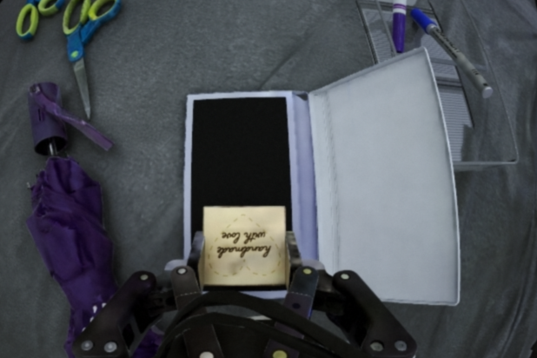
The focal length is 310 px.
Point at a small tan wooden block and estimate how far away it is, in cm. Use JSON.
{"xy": [255, 245], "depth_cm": 18.1}
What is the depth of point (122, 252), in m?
0.270
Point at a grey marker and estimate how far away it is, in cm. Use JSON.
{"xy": [461, 60], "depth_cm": 22.2}
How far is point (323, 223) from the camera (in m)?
0.267
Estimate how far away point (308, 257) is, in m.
0.265
